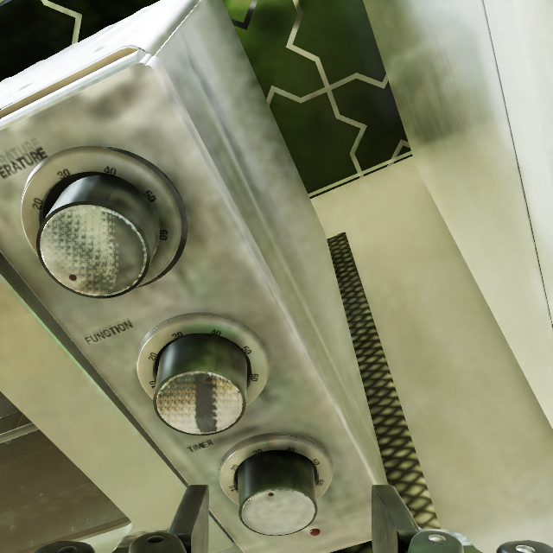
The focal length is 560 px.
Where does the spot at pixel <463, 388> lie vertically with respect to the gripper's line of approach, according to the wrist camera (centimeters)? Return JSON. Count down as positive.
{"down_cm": -0.8}
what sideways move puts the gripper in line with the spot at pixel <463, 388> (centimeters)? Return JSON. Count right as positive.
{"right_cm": 10.8}
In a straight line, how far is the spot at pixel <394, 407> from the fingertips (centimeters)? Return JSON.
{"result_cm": 18.0}
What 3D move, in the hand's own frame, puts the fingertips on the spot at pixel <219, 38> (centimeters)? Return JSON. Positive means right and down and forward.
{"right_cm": -3.6, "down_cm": -20.6, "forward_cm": 12.6}
